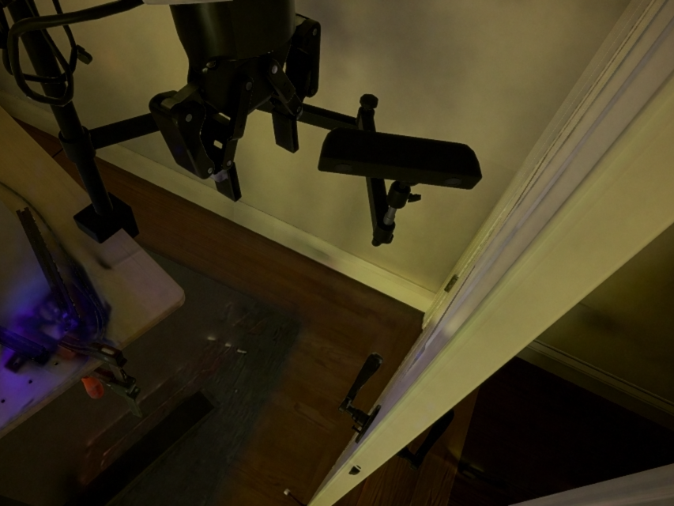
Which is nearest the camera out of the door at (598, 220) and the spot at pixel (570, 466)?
door at (598, 220)
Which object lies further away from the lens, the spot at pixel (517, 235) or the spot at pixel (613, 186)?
spot at pixel (517, 235)
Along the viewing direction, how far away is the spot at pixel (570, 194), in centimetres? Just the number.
19.6
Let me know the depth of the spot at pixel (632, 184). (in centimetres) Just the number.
17.8
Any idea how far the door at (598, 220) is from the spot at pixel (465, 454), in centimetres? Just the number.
157.1
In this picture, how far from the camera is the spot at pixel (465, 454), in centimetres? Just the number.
156.8
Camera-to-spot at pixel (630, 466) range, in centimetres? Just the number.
163.3
